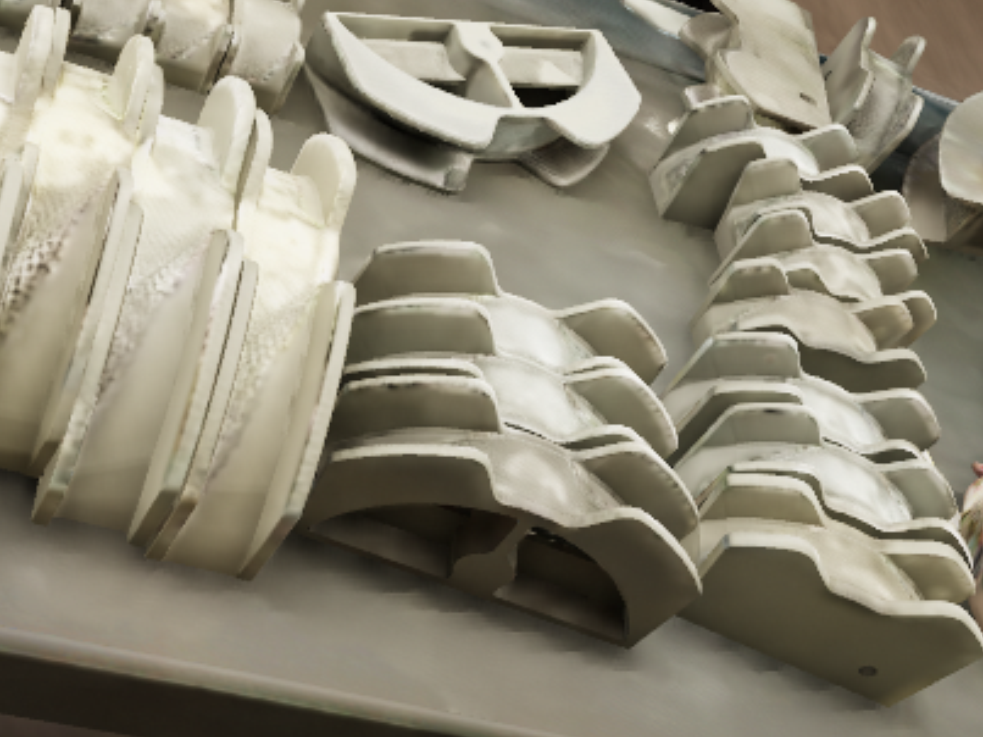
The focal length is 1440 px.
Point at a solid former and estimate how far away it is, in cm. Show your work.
Position in the image: (840, 594)
Edges: (801, 670), (861, 532)
Apparent size = sqrt((861 - 801)^2 + (670 - 532)^2) = 150 px
True size: about 5.5 cm
Distance = focal length * true size / apparent size = 1440 * 5.5 / 150 = 52.8 cm
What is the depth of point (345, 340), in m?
0.424
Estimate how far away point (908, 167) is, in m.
0.782
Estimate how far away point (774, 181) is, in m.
0.640
